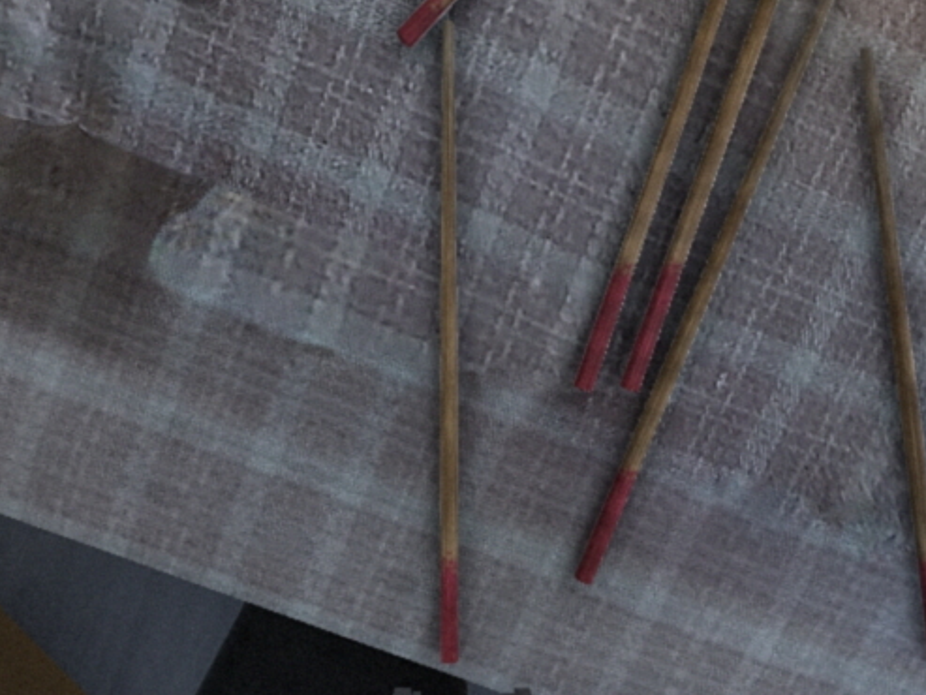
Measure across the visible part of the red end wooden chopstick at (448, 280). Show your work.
Real span ≈ 22.2 cm
Opposite edges: (448, 20), (448, 662)
Span in pixels = 662 − 20 = 642 px
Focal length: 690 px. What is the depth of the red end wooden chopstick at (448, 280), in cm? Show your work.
Depth = focal length × real span ÷ span in pixels = 690 × 22.2 ÷ 642 = 23.9 cm
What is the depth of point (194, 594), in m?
1.07
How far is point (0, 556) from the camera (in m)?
1.05
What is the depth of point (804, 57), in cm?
22.0
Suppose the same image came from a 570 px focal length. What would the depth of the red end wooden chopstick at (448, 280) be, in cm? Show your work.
Depth = focal length × real span ÷ span in pixels = 570 × 22.2 ÷ 642 = 19.7 cm
